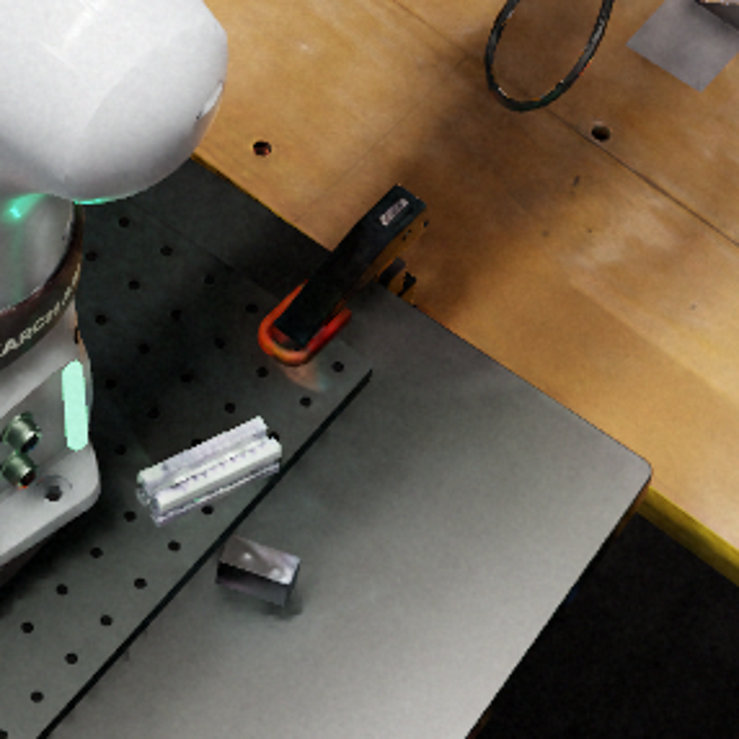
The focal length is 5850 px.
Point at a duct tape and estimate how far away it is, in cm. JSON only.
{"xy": [673, 40], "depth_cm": 299.5}
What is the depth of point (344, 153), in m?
2.929
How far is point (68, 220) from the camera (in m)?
2.543
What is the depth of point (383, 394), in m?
2.761
